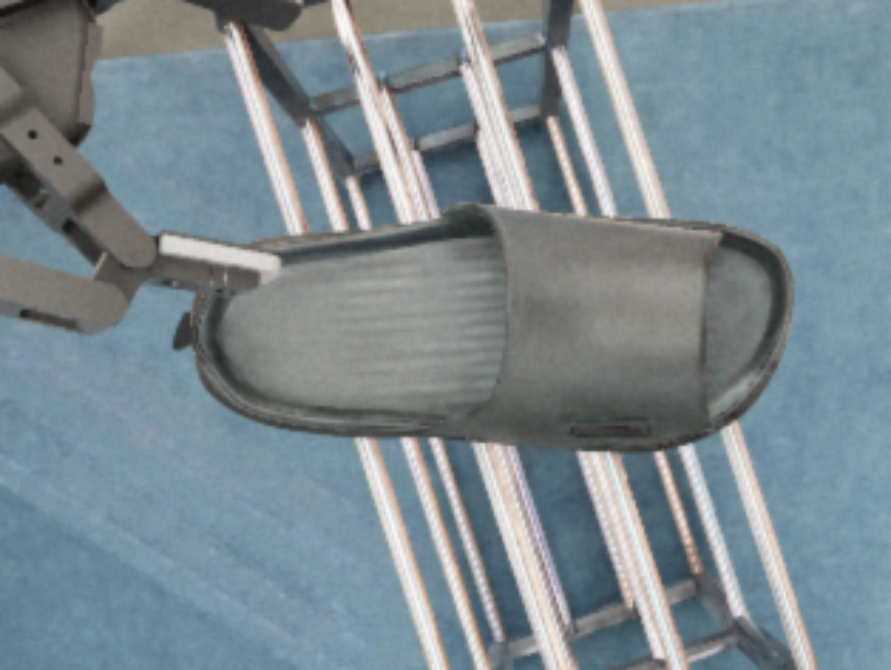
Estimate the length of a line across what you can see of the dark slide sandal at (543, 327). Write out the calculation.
Actual span ≈ 27.2 cm
Endpoints: (190, 307), (785, 341)
Span in the image = √((785 − 190)² + (341 − 307)²) = 596 px
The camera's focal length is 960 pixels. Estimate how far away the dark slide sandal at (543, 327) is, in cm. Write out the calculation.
Distance from the camera = focal length × actual span ÷ span in the image = 960 × 27.2 ÷ 596 = 43.8 cm
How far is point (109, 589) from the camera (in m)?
0.801
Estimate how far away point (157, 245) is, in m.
0.291
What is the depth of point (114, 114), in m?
0.810
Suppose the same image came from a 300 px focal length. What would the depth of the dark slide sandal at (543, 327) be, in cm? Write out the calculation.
Distance from the camera = focal length × actual span ÷ span in the image = 300 × 27.2 ÷ 596 = 13.7 cm
